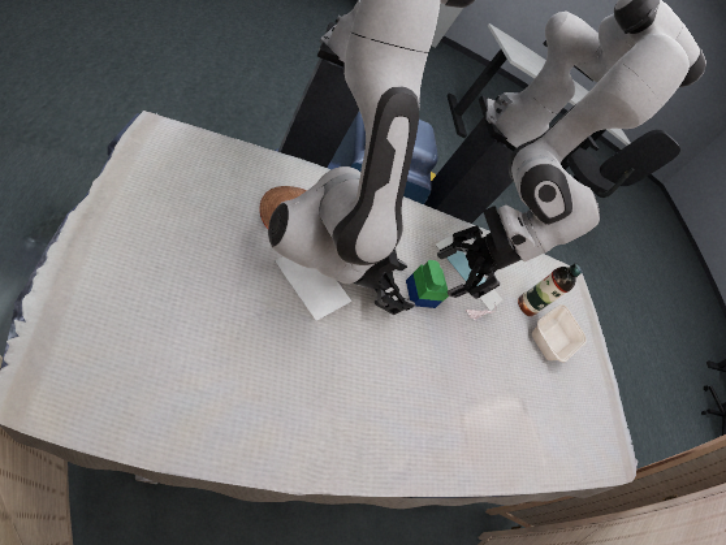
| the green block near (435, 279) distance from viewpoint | 0.818 metres |
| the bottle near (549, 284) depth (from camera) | 0.943 metres |
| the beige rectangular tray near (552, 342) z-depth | 1.010 metres |
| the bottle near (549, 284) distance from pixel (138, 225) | 0.903 metres |
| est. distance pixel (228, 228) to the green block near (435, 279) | 0.415 metres |
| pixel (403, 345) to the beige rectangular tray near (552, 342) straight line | 0.464 metres |
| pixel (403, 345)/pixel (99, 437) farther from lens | pixel (403, 345) |
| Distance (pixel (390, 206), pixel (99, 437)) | 0.528 metres |
